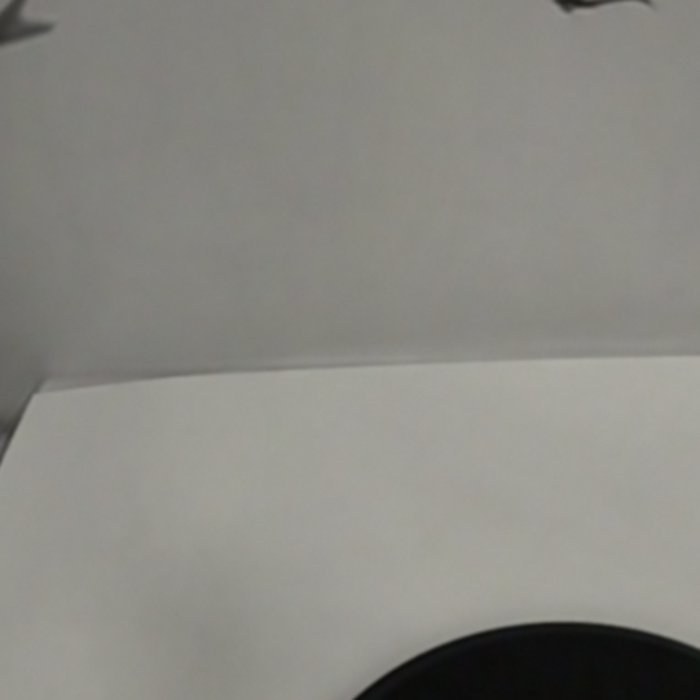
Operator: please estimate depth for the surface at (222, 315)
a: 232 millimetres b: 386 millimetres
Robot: a
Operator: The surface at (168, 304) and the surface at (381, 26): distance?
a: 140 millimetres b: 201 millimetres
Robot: a
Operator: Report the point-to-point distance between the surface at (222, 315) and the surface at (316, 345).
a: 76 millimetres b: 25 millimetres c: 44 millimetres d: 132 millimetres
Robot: c
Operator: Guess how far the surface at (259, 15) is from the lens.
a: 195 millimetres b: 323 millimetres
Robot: a
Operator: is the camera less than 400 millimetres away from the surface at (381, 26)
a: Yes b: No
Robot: a
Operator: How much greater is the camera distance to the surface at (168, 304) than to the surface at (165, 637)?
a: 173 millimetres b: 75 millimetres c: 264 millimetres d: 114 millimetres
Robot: d
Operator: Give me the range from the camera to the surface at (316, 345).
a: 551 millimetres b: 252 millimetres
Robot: b
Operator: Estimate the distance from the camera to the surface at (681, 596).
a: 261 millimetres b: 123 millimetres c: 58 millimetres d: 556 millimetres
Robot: b
